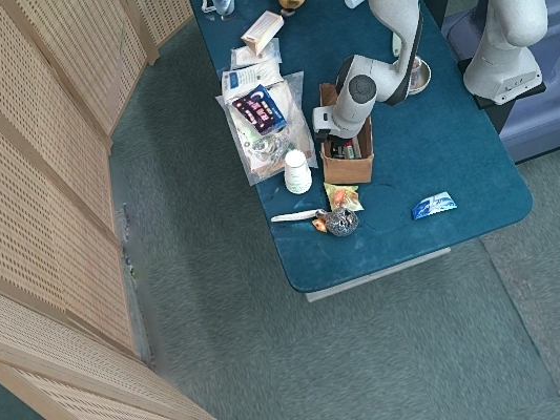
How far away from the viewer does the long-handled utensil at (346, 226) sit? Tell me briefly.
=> It's about 1.60 metres away.
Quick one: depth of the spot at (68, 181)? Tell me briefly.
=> Its depth is about 2.05 metres.
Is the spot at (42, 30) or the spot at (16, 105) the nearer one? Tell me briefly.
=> Looks like the spot at (16, 105).
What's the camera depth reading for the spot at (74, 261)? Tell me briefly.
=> The spot at (74, 261) sits about 1.88 metres away.
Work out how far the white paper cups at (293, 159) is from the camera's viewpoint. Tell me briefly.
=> Its depth is about 1.59 metres.
